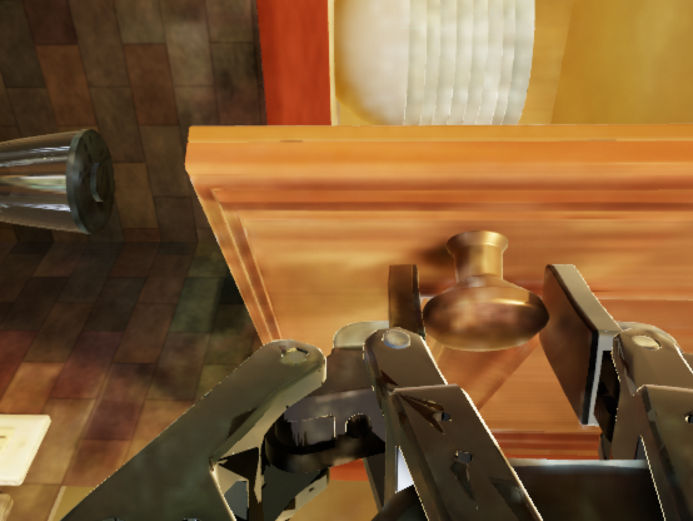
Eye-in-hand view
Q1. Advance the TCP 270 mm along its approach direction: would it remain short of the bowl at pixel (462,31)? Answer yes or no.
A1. Yes.

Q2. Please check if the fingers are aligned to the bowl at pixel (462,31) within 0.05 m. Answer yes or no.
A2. No.

